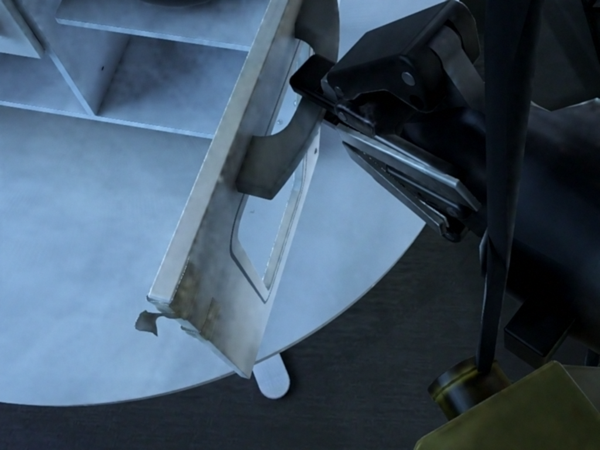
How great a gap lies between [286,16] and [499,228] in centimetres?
18.6

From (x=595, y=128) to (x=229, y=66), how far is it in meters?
0.492

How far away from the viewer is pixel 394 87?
159 millimetres

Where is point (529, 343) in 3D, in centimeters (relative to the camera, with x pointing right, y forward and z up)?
(7.0, 14.4, -3.6)

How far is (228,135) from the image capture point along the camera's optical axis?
19.9 centimetres

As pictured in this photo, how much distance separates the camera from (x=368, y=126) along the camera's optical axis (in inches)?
7.80

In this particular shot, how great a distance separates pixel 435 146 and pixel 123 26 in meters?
0.341

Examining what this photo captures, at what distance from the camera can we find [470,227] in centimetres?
21.6

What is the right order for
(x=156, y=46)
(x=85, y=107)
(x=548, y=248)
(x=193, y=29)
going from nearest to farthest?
1. (x=548, y=248)
2. (x=193, y=29)
3. (x=85, y=107)
4. (x=156, y=46)

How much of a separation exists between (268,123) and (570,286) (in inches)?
6.49

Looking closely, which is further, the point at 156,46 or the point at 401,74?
the point at 156,46

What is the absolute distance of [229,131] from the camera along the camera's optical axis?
0.200 meters

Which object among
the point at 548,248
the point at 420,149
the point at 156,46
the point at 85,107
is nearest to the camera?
the point at 548,248

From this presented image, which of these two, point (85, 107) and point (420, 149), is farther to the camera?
point (85, 107)

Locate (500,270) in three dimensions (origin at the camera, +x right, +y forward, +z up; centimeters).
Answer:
(4.0, 9.4, -0.9)

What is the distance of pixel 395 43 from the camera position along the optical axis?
0.154 m

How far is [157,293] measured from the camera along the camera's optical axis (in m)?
0.172

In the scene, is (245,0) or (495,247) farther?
(245,0)

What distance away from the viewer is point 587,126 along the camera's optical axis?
14.3cm

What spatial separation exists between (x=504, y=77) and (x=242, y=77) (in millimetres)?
175

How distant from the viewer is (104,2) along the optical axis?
42.1cm

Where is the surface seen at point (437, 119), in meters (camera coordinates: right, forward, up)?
(0.048, 0.167, 0.037)

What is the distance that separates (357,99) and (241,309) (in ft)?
0.551
